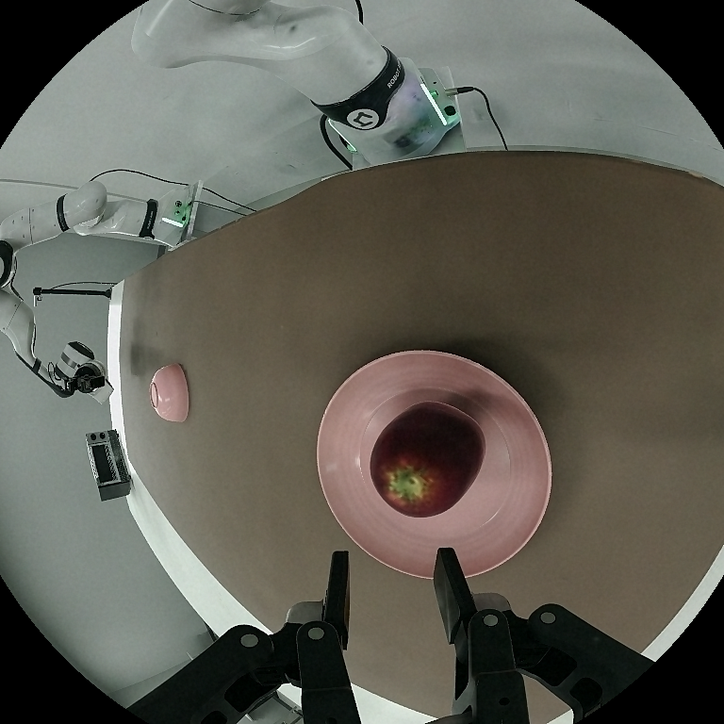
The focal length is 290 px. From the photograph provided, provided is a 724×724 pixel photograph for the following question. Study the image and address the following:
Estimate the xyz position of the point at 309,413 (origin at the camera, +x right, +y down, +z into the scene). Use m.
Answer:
(-0.055, 0.054, 0.300)

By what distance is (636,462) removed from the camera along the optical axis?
0.137 meters

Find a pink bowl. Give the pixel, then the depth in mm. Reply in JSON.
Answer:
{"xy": [166, 403], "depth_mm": 445}

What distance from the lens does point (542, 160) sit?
0.163 meters

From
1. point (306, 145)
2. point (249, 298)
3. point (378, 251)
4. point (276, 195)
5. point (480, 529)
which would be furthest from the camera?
point (276, 195)

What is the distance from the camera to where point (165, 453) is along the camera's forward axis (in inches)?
23.41

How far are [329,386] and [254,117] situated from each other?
3.572ft

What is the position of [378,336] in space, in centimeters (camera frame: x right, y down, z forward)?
(1.4, -2.3, 25.2)

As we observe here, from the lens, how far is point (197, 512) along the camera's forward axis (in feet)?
1.682

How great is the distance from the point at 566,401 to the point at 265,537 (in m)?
0.427

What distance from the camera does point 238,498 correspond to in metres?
0.397

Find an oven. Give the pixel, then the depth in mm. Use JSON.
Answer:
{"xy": [108, 461], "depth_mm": 946}

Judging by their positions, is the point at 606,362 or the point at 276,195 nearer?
the point at 606,362

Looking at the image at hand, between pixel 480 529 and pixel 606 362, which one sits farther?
pixel 480 529

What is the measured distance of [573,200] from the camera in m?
0.155

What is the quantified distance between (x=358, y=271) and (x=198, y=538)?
710mm

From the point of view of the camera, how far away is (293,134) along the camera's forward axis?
2.863 ft

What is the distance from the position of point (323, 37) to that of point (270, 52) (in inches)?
2.04

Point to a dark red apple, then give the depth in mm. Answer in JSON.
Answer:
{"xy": [425, 477], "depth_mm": 142}

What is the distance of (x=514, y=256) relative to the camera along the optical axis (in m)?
0.187
